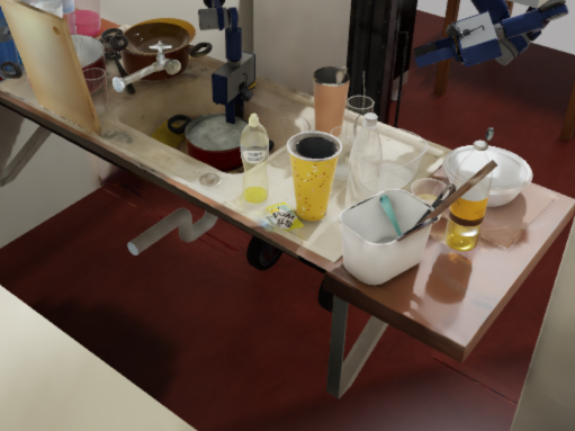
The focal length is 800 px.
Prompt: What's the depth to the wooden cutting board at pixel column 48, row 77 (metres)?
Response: About 2.00 meters

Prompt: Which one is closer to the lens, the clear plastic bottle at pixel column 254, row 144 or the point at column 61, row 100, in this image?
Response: The clear plastic bottle at pixel column 254, row 144

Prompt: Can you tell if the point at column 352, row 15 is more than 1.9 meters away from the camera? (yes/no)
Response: Yes

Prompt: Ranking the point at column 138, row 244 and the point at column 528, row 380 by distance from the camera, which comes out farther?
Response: The point at column 138, row 244

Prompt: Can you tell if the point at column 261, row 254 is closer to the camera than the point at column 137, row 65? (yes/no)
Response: No

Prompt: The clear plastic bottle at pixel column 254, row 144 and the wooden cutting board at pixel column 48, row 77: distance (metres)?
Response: About 0.65 meters

